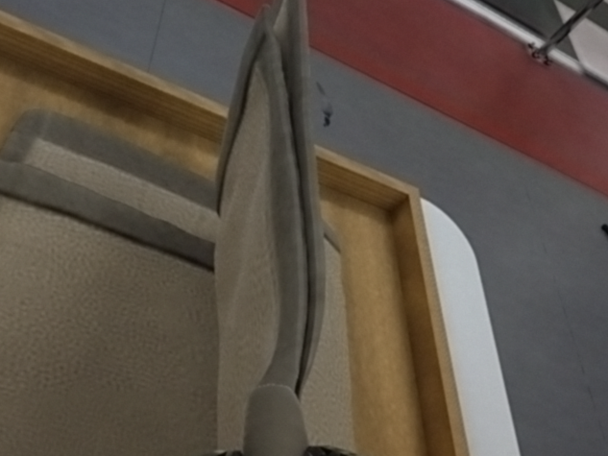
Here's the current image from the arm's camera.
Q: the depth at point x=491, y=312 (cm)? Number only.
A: 184.6
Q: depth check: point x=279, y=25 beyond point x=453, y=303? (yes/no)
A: no
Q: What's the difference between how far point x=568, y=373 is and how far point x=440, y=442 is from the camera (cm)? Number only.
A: 154.5
